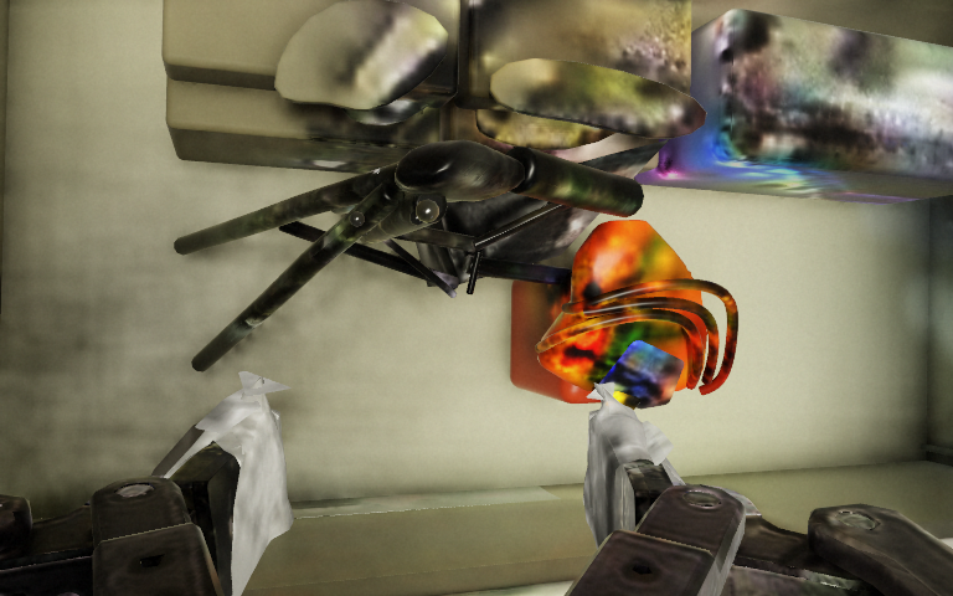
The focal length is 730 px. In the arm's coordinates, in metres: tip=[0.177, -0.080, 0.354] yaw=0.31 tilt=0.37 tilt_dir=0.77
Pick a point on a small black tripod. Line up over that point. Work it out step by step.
Small black tripod: pixel (563, 181)
Spot straight below the gripper: (309, 350)
Offset right in the image ≈ 0.067 m
Offset up in the image ≈ 0.072 m
Image right, in the arm's axes = (cos(yaw), sin(yaw)) = (cos(0.31), sin(0.31)) = (0.952, 0.305)
Image up, in the arm's axes = (-sin(yaw), cos(yaw)) = (-0.305, 0.952)
Move = offset right × image right + offset up × image up = 0.067 × (0.952, 0.305) + 0.072 × (-0.305, 0.952) = (0.042, 0.089) m
New position = tip + move = (0.177, -0.080) + (0.042, 0.089) = (0.219, 0.009) m
Length of the move = √(0.042² + 0.089²) = 0.098 m
Lined up before moving (within 0.02 m)? 0.098 ≥ 0.02, so no
